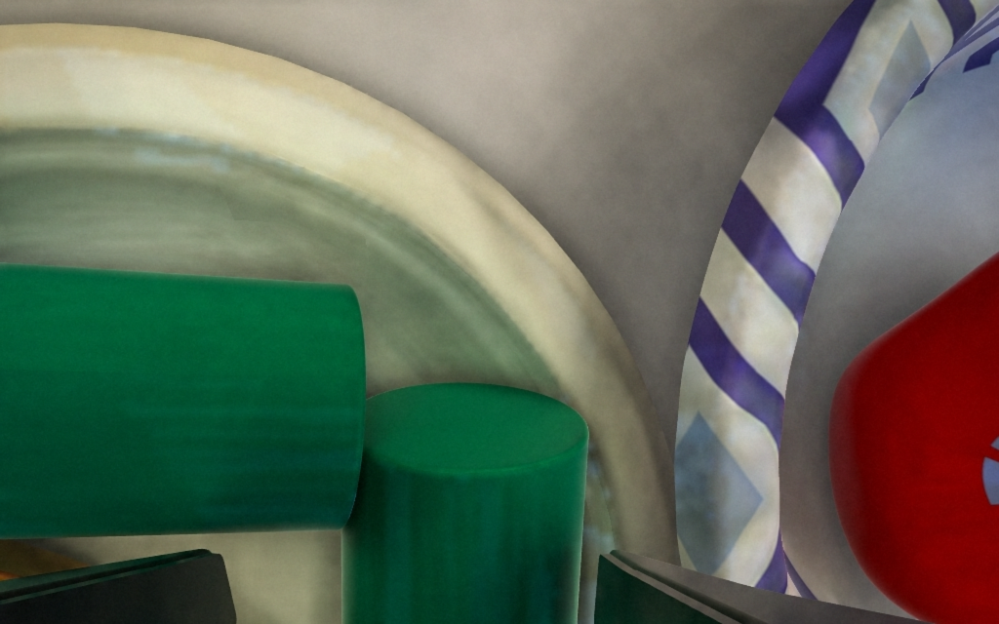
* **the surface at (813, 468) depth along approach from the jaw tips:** 4.2cm
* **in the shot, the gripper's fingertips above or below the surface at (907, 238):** below
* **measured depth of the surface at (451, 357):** 11.9cm
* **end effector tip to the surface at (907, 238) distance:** 9.7cm
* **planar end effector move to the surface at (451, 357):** right: 0.3cm and up: 1.0cm
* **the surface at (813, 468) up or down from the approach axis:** down
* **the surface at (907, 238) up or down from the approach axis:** up
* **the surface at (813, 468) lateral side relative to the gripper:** right
